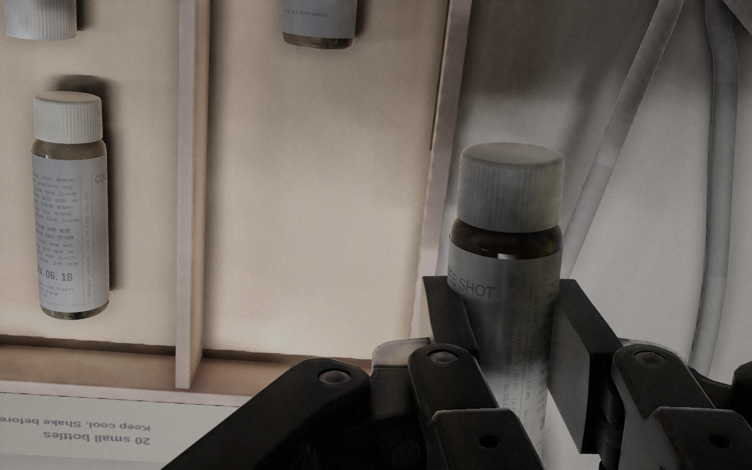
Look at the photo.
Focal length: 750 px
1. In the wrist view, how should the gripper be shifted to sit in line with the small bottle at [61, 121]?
Shift it 12.7 cm to the left and 2.9 cm up.
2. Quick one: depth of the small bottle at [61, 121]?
Approximately 24.2 cm.
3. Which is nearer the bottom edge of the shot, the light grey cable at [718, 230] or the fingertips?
The fingertips are closer to the bottom edge than the light grey cable at [718, 230].
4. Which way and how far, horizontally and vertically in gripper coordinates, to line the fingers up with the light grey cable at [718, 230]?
To line the gripper up with the light grey cable at [718, 230] in its own frame, it should move 10.5 cm to the right and 1.7 cm down.
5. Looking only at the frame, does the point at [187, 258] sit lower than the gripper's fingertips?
No.
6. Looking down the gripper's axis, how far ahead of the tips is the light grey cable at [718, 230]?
11.0 cm or so.
